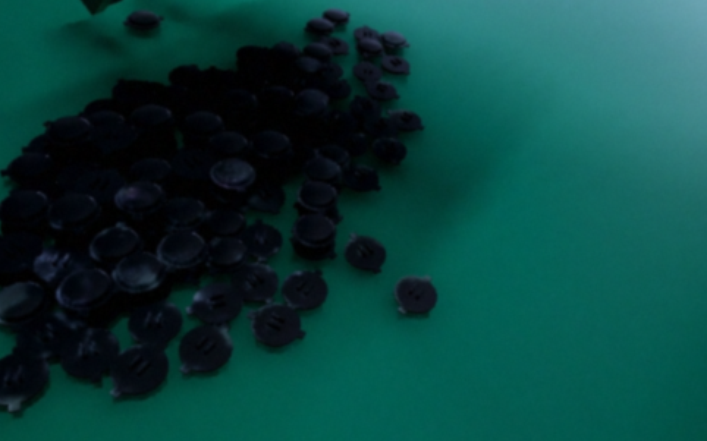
How much distance separates the camera from the spot at pixel [35, 265]?
a: 13.5 cm
b: 25.4 cm
=> a
How much distance separates the camera from the spot at pixel [209, 166]?
a: 4.0 cm
b: 8.0 cm
c: 15.7 cm
=> c
How much distance separates the camera from the spot at pixel [115, 182]?
a: 7.7 cm
b: 14.8 cm
=> b
How much distance separates the camera from the spot at pixel [321, 180]?
a: 16.5 cm
b: 2.5 cm
c: 8.7 cm
d: 4.6 cm
=> a
How much distance separates the camera from the spot at pixel [112, 194]?
a: 31.7 cm
b: 151.3 cm
c: 69.3 cm
d: 14.5 cm
=> d
How much distance separates the camera from the spot at pixel [91, 243]?
a: 28.1 cm
b: 14.0 cm
=> b
depth of the spot at pixel [277, 334]
a: 23.0 cm
b: 13.8 cm
c: 38.4 cm
=> b
